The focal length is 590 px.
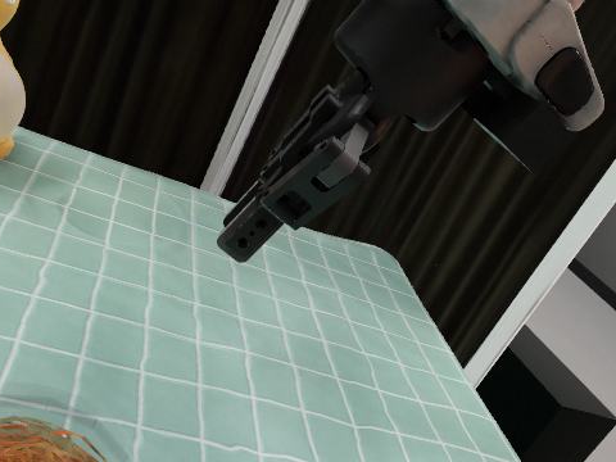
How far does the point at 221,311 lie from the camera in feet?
1.54

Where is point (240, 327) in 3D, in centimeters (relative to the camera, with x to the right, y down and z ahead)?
(-5.3, 7.6, 46.0)

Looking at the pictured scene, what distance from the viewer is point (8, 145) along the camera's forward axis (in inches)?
20.16

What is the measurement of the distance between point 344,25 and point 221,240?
0.14 meters

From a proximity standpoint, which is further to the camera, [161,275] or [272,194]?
[161,275]

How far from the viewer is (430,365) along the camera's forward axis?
0.55 meters

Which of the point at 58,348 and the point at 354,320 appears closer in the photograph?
the point at 58,348

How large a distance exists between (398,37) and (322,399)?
0.857 feet

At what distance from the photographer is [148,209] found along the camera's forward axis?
1.846ft

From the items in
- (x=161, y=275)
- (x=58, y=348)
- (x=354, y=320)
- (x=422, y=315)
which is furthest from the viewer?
(x=422, y=315)

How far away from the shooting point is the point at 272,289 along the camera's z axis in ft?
1.77

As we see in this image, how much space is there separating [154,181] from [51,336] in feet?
0.96

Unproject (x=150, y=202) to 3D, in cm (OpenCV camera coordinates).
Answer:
(-15.5, -2.8, 57.8)

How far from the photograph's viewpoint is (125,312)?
0.41 m

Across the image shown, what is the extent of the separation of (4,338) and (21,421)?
10.9cm

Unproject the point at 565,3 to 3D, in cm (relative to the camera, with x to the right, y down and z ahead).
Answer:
(11.6, -10.3, 27.2)

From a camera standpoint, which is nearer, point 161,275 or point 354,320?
point 161,275

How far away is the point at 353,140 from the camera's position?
0.28m

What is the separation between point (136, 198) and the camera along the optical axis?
57.1 cm

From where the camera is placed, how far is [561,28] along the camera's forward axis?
0.912 feet

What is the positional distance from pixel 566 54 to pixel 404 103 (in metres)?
0.08

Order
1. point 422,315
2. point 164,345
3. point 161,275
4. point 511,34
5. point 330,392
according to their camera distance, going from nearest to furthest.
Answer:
point 511,34
point 164,345
point 330,392
point 161,275
point 422,315

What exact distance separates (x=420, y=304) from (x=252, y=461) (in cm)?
35.6
